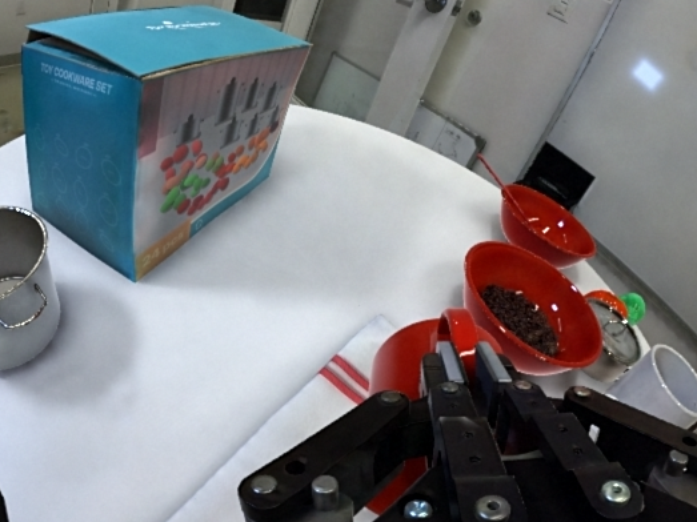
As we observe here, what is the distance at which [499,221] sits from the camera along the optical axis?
583mm

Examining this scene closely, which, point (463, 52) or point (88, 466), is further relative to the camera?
point (463, 52)

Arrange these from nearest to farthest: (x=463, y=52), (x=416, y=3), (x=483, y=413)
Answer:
(x=483, y=413)
(x=416, y=3)
(x=463, y=52)

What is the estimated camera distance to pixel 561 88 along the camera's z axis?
1105mm

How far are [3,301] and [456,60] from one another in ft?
4.963

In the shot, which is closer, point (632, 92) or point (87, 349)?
point (87, 349)

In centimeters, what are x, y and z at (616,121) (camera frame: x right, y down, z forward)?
(80.3, -42.9, 100.1)

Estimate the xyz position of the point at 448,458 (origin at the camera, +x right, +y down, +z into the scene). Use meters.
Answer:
(0.021, 0.042, 0.078)

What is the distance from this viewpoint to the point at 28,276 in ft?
0.617

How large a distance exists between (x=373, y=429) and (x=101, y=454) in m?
0.192

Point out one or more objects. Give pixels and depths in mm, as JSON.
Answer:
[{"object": "teal box", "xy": [153, 81], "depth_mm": 208}, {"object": "red bowl", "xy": [545, 284], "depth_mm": 413}]

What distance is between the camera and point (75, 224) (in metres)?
0.289

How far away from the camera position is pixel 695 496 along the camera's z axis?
0.061 metres

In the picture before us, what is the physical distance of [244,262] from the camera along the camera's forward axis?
0.353 meters

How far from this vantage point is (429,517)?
0.068 metres

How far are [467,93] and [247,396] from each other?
139.2cm

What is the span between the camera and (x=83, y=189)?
26.2 centimetres

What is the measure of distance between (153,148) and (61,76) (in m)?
0.094
